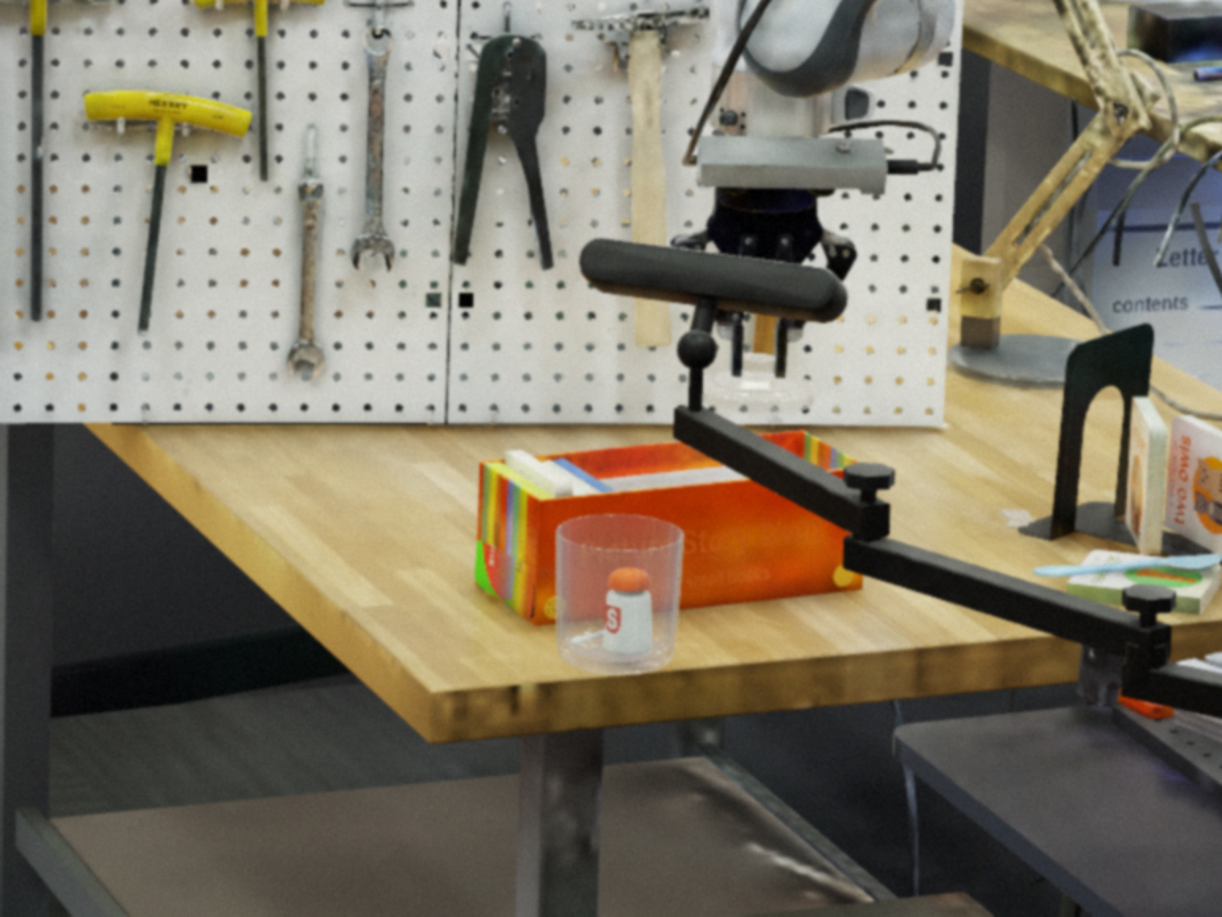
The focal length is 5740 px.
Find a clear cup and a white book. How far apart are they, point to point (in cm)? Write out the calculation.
Clear cup: pixel (633, 635), depth ≈ 399.0 cm
White book: pixel (1194, 483), depth ≈ 435.9 cm
Gap across the image ≈ 42.2 cm
Depth gap = 435.9 − 399.0 = 36.9 cm
Total distance = √(gap across the image² + depth gap²) = √(42.2² + 36.9²) = 56.1 cm
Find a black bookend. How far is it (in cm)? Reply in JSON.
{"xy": [1089, 371], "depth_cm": 436.0}
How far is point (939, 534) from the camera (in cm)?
437.5
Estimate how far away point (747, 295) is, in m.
3.634
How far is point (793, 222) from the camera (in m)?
4.138
